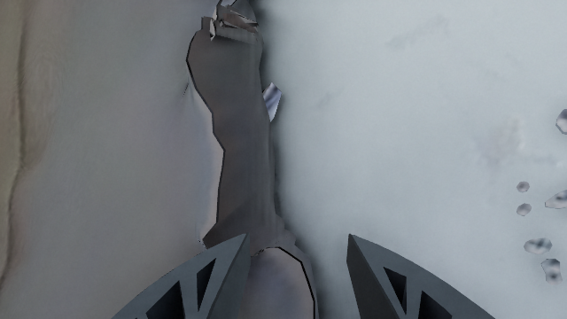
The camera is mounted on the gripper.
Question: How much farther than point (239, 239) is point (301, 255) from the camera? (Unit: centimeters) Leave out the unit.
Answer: 2.4

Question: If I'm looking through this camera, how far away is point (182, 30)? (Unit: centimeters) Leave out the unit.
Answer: 15.8

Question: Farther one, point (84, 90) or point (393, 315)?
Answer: point (84, 90)

